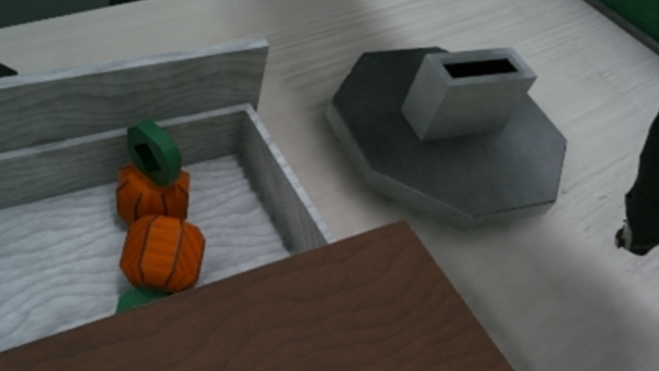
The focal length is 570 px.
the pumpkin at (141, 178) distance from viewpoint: 231 millimetres.
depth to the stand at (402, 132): 330 millimetres.
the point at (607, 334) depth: 290 millimetres.
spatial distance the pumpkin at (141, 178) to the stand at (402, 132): 156 millimetres.
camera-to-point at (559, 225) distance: 332 millimetres.
